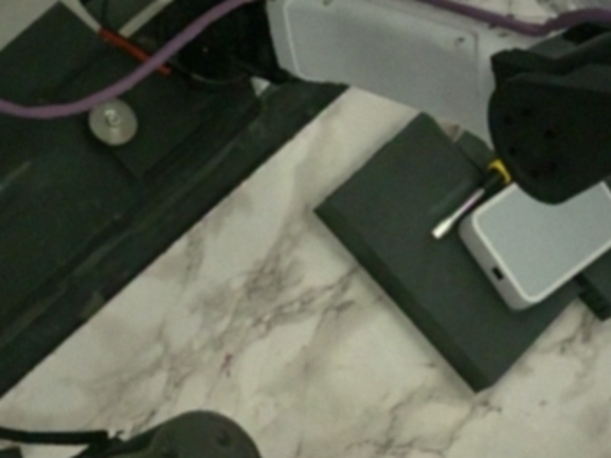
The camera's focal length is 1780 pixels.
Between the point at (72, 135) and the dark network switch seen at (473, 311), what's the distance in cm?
27.4
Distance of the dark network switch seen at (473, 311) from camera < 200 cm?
Yes
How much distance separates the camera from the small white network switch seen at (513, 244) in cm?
113.0
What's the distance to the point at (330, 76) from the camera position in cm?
98.2
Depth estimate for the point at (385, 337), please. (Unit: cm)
113.2
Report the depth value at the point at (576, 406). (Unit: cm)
116.9
